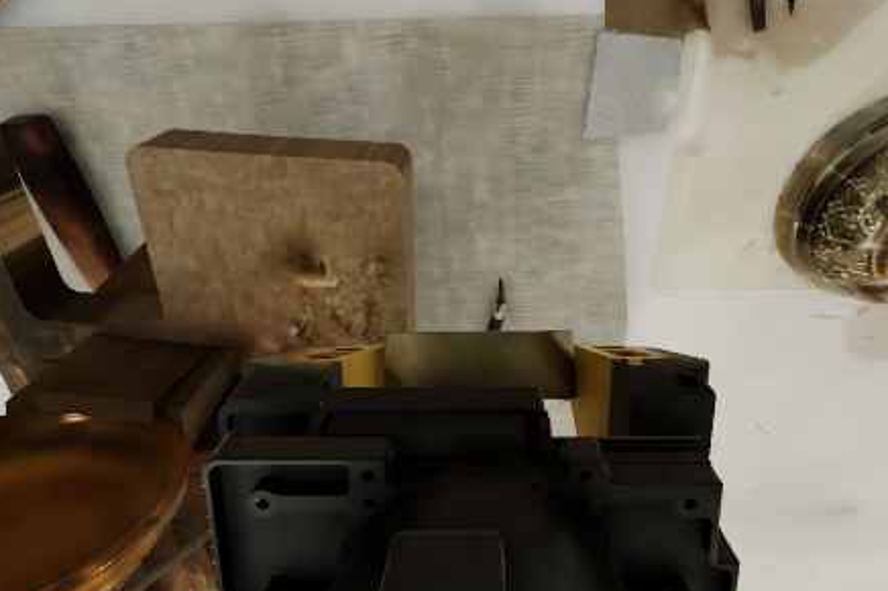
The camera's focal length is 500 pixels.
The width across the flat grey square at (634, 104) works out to 8.8 centimeters.
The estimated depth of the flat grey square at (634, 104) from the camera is 48.6 centimeters.
